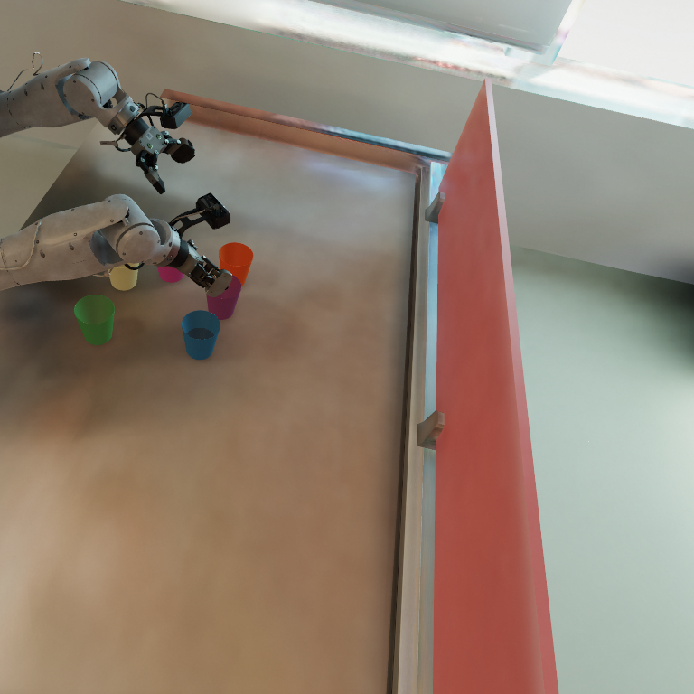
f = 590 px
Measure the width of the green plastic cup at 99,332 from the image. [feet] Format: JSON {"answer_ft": 0.2}
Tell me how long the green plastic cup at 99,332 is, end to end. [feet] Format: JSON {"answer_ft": 0.3}
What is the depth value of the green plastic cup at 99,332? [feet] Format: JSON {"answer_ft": 3.9}
